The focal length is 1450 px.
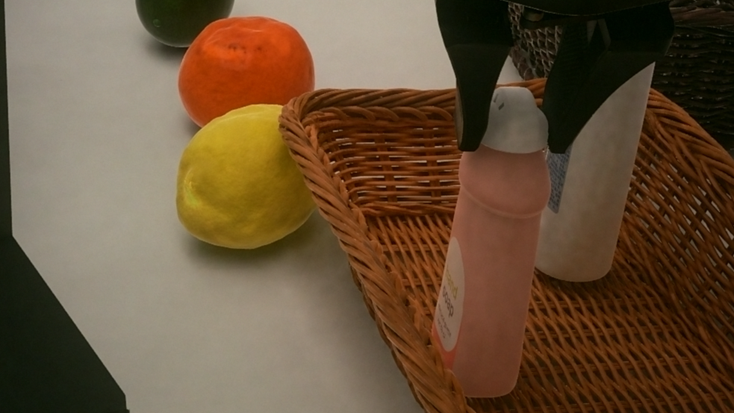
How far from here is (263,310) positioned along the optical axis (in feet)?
2.130

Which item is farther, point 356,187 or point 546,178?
point 356,187

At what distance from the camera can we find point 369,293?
0.535m

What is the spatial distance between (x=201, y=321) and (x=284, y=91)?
177 mm

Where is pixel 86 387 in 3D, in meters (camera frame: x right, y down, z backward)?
(-0.040, 0.026, -0.208)

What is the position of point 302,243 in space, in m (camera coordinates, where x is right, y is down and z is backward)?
(-0.032, 0.018, -0.702)

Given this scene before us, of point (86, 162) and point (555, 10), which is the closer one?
point (555, 10)

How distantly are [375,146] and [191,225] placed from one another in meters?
0.096

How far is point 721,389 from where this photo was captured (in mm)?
597

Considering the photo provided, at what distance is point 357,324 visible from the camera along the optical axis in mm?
644

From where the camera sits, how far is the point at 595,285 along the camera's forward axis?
661 millimetres

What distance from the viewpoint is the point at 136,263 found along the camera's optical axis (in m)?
0.678

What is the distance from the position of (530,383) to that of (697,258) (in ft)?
0.387

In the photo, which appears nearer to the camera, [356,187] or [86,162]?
[356,187]

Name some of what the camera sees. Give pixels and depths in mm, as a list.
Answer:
- orange brown wicker basket [328, 110]: 673 mm

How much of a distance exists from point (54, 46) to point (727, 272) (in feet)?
1.483

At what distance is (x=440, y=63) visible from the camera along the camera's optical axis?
0.904 meters

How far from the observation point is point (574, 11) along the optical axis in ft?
1.483
